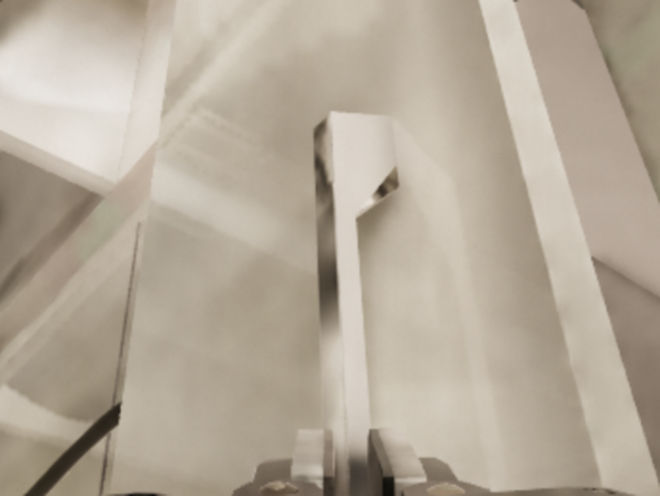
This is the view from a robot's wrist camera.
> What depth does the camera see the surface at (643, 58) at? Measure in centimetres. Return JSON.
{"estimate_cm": 25.5}
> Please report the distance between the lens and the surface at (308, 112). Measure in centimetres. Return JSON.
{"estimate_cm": 28.0}
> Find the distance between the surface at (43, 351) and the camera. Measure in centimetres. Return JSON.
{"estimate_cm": 70.0}
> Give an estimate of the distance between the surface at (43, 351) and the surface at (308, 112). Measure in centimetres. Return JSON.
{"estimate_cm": 49.6}
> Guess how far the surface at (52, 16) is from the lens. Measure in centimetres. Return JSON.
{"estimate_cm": 67.9}
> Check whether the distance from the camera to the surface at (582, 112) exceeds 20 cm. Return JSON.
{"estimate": true}
